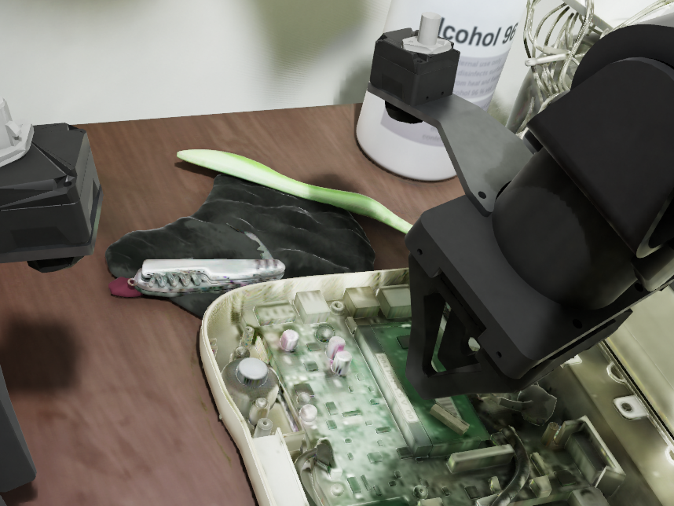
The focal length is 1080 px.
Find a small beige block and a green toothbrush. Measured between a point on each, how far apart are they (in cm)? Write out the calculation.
Small beige block: at (448, 417), depth ≈ 47.1 cm
Green toothbrush: at (361, 201), depth ≈ 59.2 cm
Difference in the image plane ≈ 10.1 cm
Depth difference = 59.2 − 47.1 = 12.1 cm
Distance = √(difference in the image plane² + depth difference²) = √(10.1² + 12.1²) = 15.8 cm
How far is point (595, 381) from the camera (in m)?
0.505
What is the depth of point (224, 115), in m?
0.653
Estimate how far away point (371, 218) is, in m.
0.606
